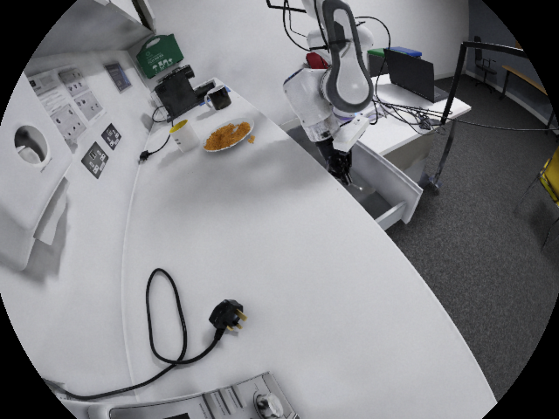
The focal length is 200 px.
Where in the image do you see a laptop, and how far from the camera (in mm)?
(407,72), 737 mm

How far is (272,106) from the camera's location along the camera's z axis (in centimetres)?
193.5

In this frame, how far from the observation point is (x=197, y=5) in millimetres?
935

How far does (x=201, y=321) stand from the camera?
0.29 metres

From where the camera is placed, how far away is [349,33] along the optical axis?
0.26m

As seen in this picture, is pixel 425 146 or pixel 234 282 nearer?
pixel 234 282

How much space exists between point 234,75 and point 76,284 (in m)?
1.92

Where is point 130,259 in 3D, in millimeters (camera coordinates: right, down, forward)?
(-398, 134, 423)

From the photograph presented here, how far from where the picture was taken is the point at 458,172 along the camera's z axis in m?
1.27

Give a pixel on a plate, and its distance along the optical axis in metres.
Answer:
[227,140], 0.580 metres

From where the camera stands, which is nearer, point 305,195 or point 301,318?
point 301,318

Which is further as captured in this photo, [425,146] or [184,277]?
[425,146]

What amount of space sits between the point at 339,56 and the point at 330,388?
1.766 feet

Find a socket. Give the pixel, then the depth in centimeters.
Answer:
(93, 165), 42.9 centimeters

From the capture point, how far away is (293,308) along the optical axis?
0.27 metres

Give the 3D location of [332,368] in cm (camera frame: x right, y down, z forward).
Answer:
(7.2, 21.6, 20.6)

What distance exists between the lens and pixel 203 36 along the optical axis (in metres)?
1.17

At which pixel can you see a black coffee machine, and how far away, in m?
(175, 97), 0.904 m

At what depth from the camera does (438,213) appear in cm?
115.0

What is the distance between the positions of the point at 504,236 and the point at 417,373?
1.67 metres

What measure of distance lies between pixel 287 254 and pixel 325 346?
0.16 meters
